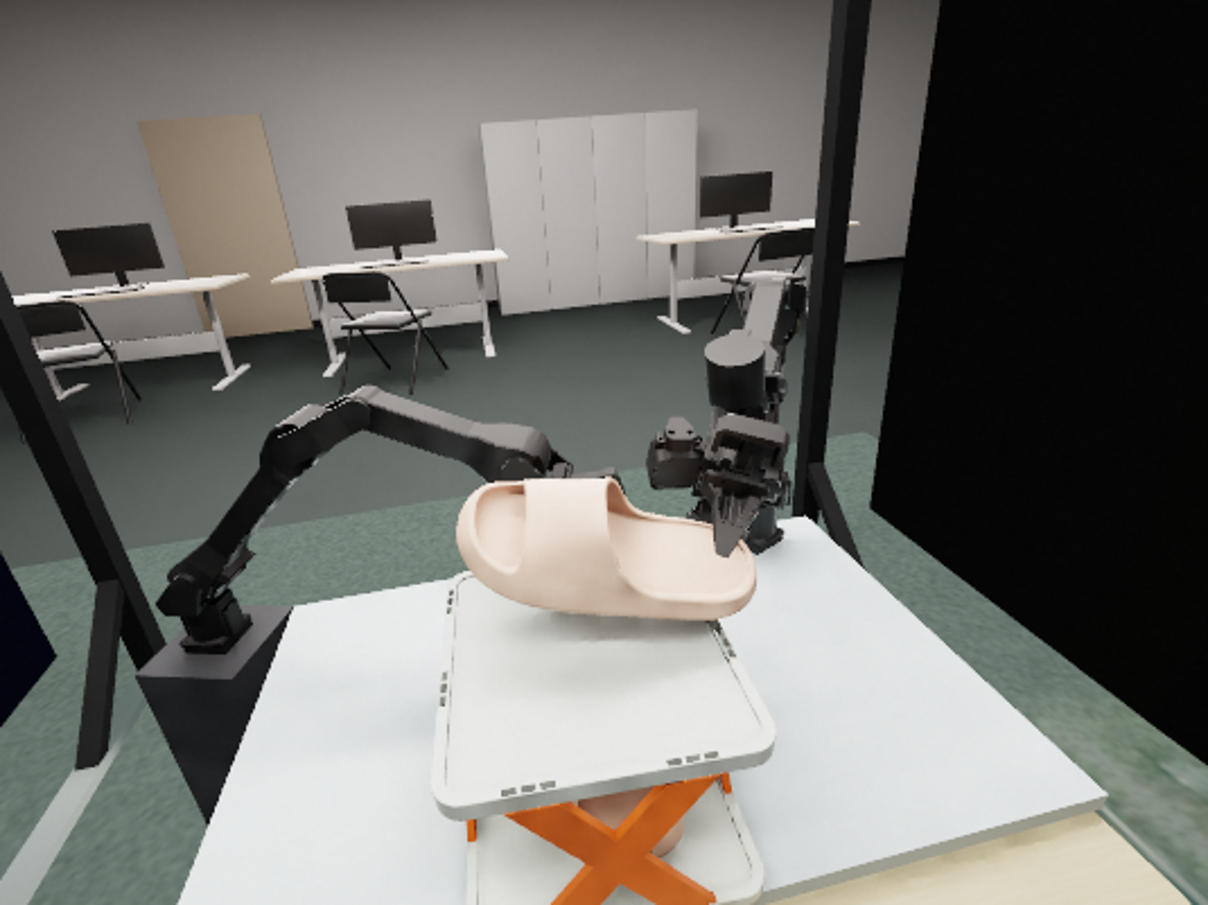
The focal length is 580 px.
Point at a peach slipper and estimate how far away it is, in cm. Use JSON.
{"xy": [592, 554], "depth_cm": 45.0}
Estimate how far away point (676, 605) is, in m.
0.472
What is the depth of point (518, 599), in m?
0.471
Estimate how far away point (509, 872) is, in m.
0.491
